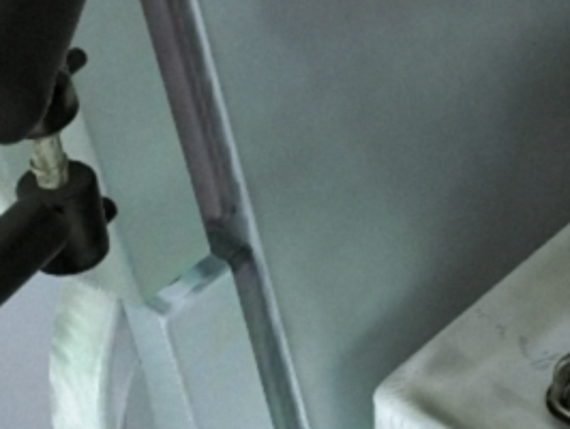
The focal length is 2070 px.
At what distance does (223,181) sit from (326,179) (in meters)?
0.065

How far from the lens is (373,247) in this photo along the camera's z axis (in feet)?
3.620

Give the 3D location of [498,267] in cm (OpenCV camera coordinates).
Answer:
(12.3, 3.0, 119.0)

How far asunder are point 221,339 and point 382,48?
168 millimetres

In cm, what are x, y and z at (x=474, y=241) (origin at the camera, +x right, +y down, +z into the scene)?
(10.7, 1.5, 116.5)

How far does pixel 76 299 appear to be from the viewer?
104.1 cm

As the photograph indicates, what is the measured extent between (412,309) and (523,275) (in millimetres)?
65

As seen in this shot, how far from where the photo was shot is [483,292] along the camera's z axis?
1.189 metres

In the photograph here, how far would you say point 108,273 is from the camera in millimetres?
997

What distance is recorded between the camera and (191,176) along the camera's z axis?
0.998 meters

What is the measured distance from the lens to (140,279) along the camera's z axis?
3.246ft

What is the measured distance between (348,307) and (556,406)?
0.124 meters

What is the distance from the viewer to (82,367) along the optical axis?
1042mm

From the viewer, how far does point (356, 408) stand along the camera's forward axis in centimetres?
114.5

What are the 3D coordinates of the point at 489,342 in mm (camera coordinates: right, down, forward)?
(110, 69, 1110)

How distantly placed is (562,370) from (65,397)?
0.833 ft

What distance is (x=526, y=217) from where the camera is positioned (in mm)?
1191
